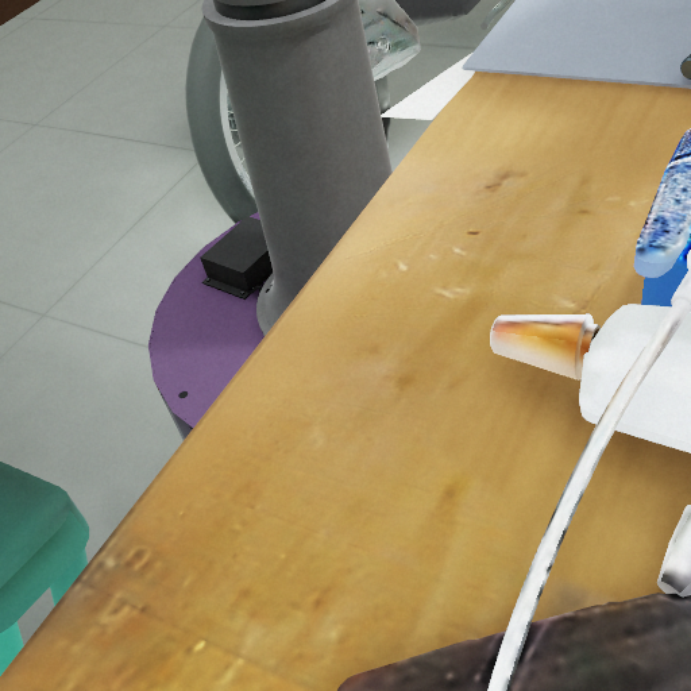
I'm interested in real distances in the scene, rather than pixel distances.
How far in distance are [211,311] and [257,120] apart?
0.357 metres

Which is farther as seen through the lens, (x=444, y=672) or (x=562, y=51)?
(x=562, y=51)

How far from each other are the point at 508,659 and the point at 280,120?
2.481ft

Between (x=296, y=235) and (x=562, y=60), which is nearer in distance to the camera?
(x=562, y=60)

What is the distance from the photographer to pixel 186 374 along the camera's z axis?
106.0 cm

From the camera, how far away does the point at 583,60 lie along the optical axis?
0.336 meters

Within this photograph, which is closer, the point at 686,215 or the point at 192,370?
the point at 686,215

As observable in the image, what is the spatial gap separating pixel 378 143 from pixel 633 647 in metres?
0.804

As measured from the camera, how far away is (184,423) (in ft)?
3.309

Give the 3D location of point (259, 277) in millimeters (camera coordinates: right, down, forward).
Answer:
(-121, -96, 1159)

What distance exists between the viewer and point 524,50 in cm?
35.0

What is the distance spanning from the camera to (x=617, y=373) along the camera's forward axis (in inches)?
7.41

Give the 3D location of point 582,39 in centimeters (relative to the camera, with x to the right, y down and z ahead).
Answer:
(10.0, -13.0, 34.8)

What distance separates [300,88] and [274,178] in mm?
114

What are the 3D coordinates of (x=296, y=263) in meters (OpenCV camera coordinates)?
(-0.059, -0.097, 0.975)

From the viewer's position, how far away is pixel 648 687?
15.3cm

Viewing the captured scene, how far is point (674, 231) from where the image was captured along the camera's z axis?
0.666 feet

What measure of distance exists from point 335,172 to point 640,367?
2.427 ft

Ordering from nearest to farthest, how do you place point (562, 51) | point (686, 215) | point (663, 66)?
point (686, 215) → point (663, 66) → point (562, 51)

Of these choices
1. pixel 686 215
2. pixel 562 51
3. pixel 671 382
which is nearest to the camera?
pixel 671 382

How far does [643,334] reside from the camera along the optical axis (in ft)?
0.639

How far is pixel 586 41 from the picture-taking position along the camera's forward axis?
1.137ft

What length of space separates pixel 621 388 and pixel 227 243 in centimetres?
104.8
